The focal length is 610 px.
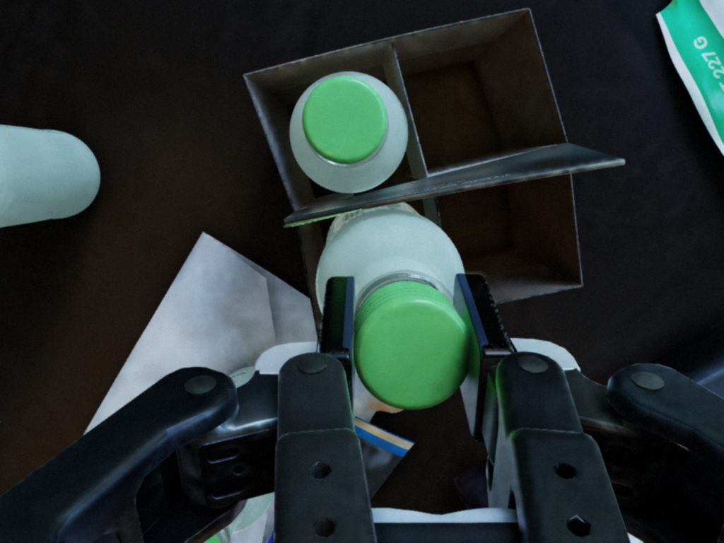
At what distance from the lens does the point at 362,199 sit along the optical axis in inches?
8.30

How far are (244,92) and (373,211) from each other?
0.18m

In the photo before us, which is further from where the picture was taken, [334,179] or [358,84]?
[334,179]

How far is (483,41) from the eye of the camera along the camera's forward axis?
27.9cm

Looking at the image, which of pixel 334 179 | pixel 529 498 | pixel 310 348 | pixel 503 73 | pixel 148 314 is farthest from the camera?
pixel 148 314

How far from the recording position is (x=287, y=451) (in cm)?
8.2

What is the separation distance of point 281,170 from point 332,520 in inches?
7.31

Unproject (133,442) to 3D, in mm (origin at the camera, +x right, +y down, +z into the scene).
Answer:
(-33, 25, 89)

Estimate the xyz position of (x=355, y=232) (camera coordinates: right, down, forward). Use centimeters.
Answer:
(-0.2, -1.2, 18.5)

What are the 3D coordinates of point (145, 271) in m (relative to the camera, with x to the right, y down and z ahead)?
(-0.128, 0.000, 0.357)

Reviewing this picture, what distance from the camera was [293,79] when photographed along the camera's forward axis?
0.27 m

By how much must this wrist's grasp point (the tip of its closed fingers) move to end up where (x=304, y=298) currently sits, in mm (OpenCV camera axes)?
(-44, 6, 203)

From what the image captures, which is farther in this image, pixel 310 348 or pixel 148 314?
pixel 148 314

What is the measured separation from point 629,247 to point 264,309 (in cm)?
21.6

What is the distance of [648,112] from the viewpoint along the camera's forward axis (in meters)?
0.34

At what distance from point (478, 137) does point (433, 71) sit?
44mm

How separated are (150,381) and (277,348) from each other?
26.8 cm

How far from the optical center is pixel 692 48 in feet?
1.08

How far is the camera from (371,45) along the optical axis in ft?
0.77

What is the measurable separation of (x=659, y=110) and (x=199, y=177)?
0.26 meters

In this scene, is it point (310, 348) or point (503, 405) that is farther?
point (310, 348)

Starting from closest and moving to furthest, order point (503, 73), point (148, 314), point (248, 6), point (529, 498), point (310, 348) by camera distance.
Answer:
point (529, 498), point (310, 348), point (503, 73), point (248, 6), point (148, 314)

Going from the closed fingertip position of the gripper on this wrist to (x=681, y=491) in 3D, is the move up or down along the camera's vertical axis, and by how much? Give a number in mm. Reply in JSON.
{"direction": "down", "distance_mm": 28}

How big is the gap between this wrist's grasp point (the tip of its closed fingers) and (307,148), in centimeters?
10.5

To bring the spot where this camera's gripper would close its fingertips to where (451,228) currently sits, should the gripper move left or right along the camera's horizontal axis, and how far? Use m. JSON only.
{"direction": "right", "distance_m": 0.041}

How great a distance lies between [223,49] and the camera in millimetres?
336

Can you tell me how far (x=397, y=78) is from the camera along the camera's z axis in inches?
9.56
